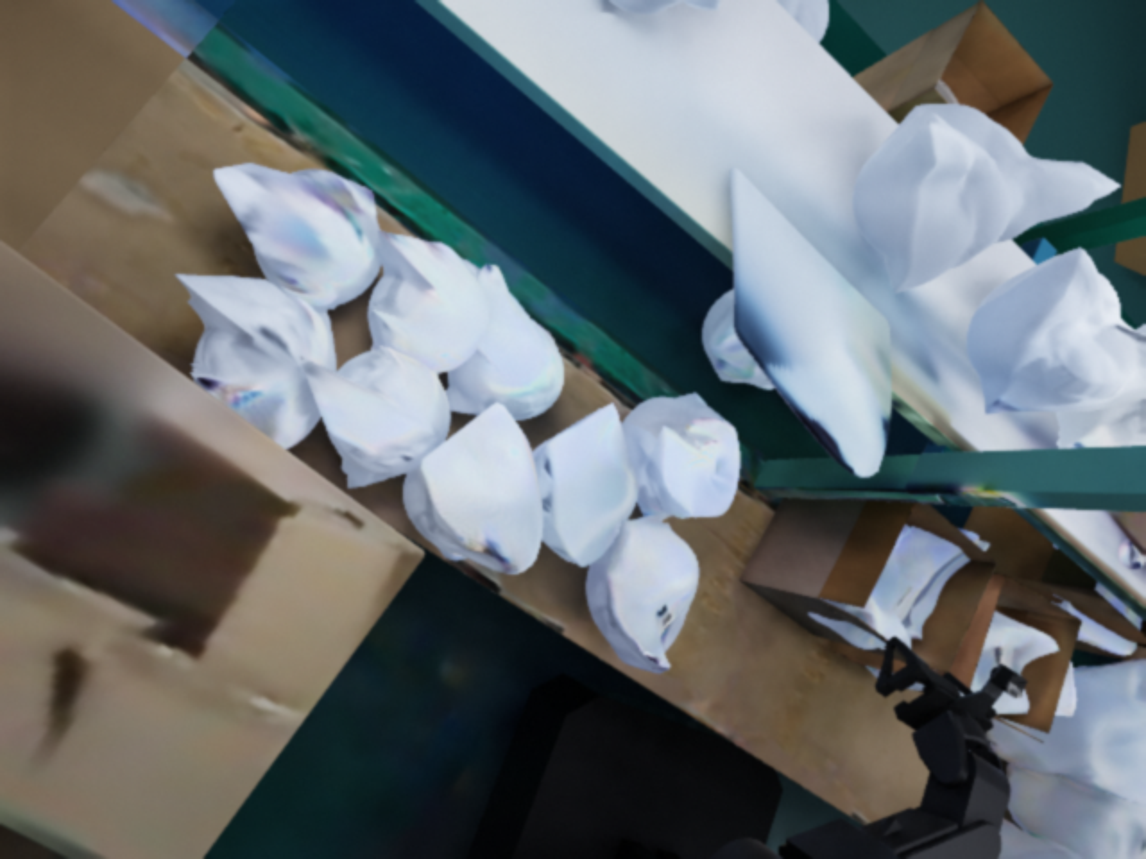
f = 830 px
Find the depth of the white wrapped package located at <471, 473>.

97.2 cm.

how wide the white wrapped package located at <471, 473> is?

15.5 cm.

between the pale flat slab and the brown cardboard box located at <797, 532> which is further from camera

The brown cardboard box.

